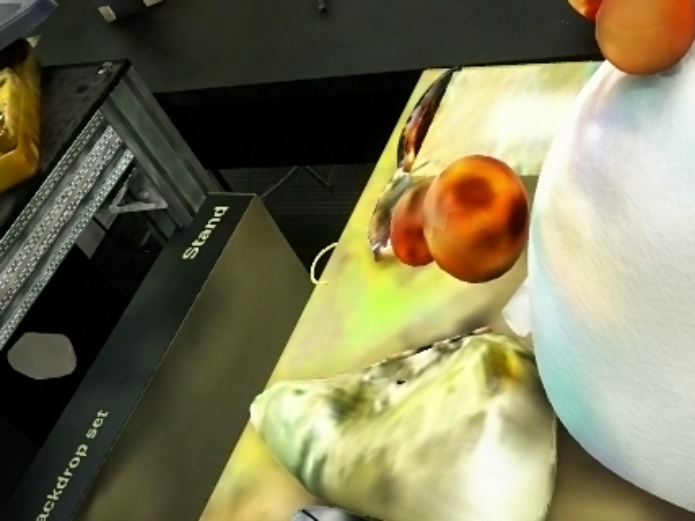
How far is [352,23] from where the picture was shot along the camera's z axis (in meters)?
0.805

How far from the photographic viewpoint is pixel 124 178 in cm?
76.6

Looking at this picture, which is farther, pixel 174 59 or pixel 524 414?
pixel 174 59

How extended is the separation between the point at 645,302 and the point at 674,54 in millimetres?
75

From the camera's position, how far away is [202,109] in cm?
105.1

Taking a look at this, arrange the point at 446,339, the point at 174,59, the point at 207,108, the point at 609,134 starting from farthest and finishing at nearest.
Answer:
the point at 207,108 → the point at 174,59 → the point at 446,339 → the point at 609,134

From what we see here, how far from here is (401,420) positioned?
0.476m

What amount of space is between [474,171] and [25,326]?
721 mm

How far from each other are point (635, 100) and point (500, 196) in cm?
8.6

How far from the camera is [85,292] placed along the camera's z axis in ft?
3.476

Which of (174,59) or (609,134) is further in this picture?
(174,59)

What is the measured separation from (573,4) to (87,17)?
58.9 centimetres

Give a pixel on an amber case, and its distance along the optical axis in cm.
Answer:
(18, 78), 73.0 cm

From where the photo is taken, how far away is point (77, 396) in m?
0.737

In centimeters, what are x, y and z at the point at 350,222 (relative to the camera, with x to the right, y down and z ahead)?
(0.2, -2.4, 60.7)

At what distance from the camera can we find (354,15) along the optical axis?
2.663 ft

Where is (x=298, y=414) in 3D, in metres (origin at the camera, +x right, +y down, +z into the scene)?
(-0.025, 0.079, 0.501)

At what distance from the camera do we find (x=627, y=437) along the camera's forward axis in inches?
13.67
